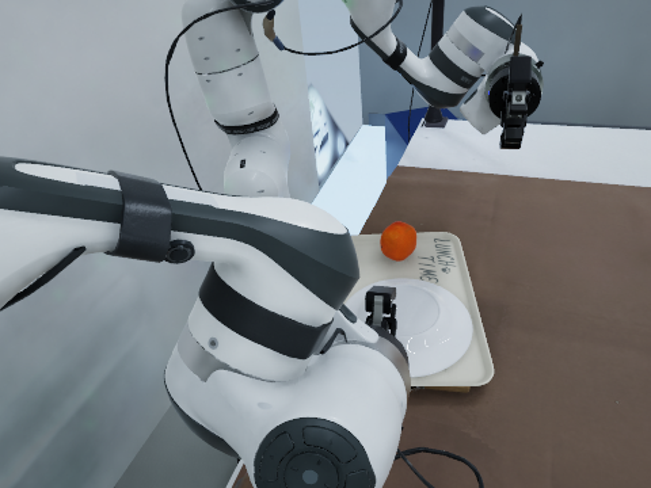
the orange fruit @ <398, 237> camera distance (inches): 36
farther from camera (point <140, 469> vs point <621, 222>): point <140, 469>
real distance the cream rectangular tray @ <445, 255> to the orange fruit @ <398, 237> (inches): 5
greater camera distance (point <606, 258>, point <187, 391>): point <606, 258>
